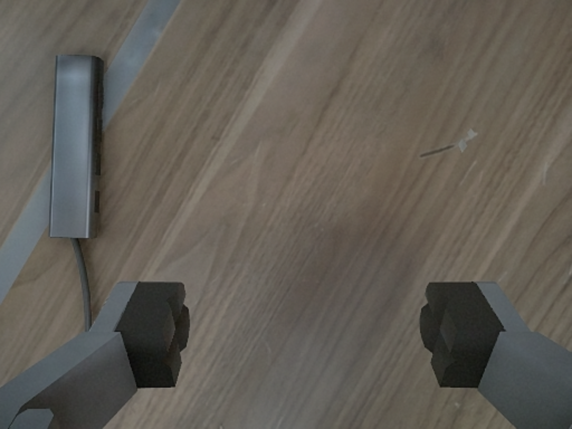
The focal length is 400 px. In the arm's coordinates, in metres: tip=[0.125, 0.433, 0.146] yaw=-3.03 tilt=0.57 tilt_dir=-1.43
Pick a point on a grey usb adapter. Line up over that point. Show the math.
Grey usb adapter: at (77, 132)
Going straight down, the gripper lands at: (298, 254)
Offset right in the image ~ -0.134 m
Offset up in the image ~ 0.074 m
Image right, in the arm's axes = (cos(yaw), sin(yaw)) = (cos(-3.03), sin(-3.03)) = (-0.994, -0.111)
Image up, in the arm's axes = (-sin(yaw), cos(yaw)) = (0.111, -0.994)
Move = offset right * image right + offset up * image up = -0.134 * (-0.994, -0.111) + 0.074 * (0.111, -0.994) = (0.141, -0.059) m
New position = tip + move = (0.125, 0.433) + (0.141, -0.059) = (0.266, 0.374) m
Length of the move = sqrt(0.141**2 + (-0.059)**2) = 0.153 m
Lined up before moving (within 0.02 m)? 0.153 >= 0.02, so no
